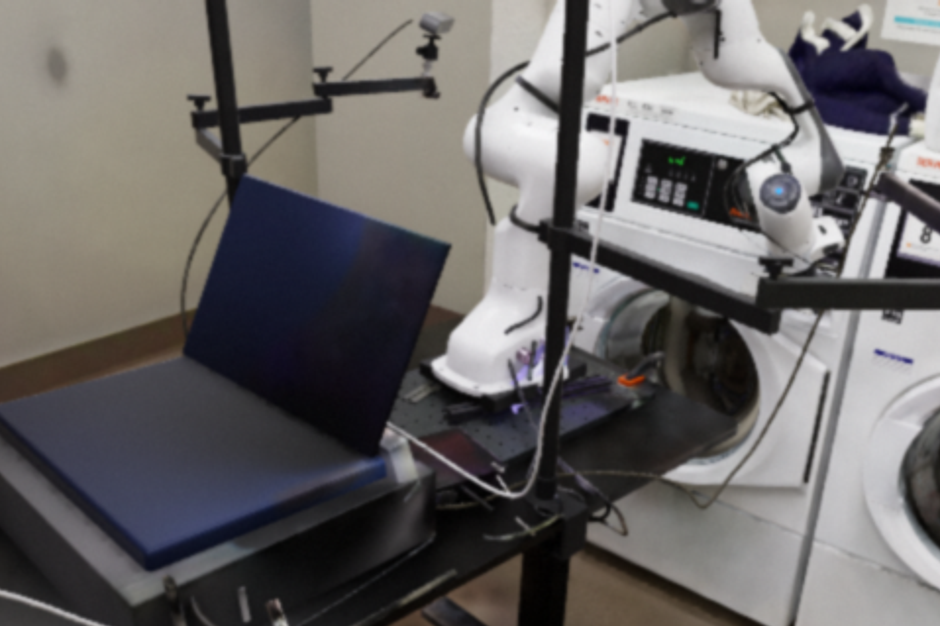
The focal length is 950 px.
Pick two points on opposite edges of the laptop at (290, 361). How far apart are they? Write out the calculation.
True size ≈ 45.4 cm
Endpoints: (105, 533), (428, 235)
Size in the image = sqrt((428 - 105)^2 + (533 - 235)^2) = 439 px
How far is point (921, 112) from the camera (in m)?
1.81
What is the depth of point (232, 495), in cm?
100.4
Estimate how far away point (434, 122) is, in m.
3.21
